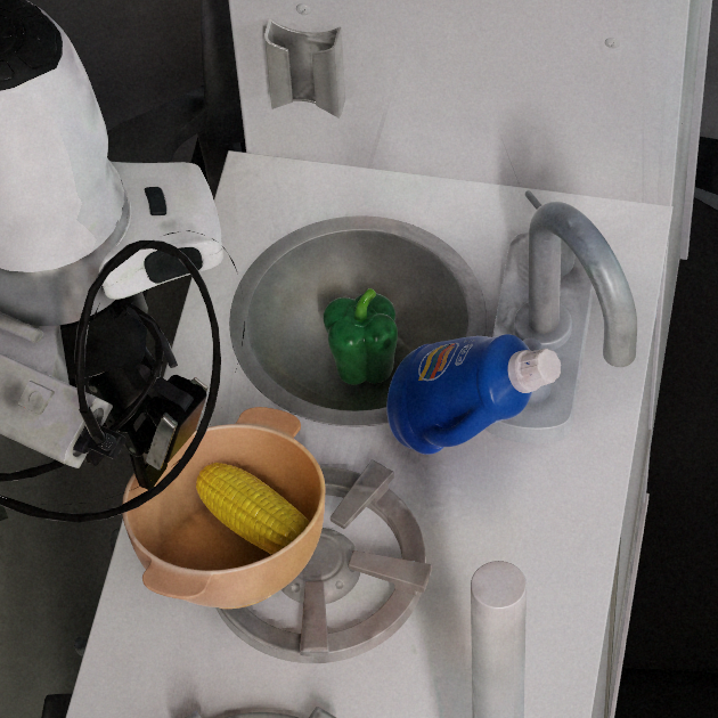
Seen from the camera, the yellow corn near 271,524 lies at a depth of 1.58 metres.
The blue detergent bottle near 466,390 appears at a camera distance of 1.62 metres.
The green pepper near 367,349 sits 1.74 metres from the camera.
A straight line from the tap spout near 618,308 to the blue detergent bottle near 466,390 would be 0.11 metres long.
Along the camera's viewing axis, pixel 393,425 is 1.66 metres out.
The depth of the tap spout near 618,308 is 1.57 metres.
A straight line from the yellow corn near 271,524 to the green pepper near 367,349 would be 0.20 metres long.
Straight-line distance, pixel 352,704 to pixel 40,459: 1.21 metres.
